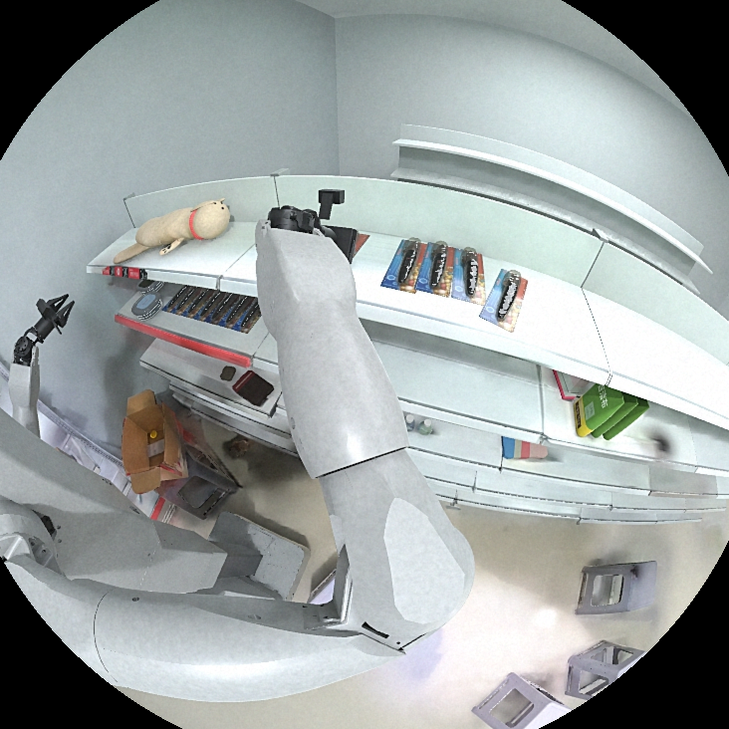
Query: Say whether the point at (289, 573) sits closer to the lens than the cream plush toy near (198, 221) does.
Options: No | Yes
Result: No
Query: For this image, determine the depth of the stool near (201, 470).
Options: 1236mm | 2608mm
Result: 1236mm
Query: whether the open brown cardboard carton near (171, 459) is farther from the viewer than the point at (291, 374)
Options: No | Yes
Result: Yes
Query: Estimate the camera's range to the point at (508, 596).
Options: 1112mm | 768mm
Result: 1112mm
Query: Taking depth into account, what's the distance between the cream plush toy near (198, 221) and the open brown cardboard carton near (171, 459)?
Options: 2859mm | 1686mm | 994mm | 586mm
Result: 994mm
